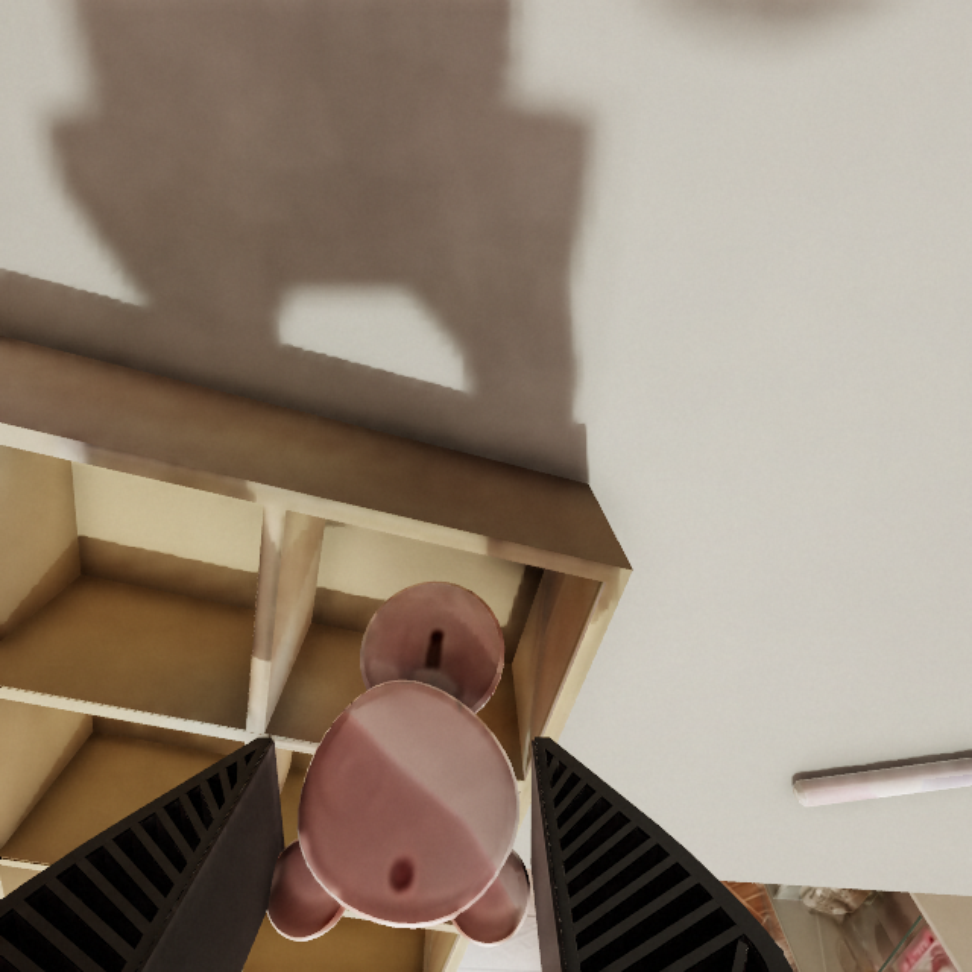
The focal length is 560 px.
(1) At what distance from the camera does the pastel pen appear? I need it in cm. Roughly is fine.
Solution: 21 cm.
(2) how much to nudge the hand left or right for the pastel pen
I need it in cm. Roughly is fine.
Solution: Right 19 cm.
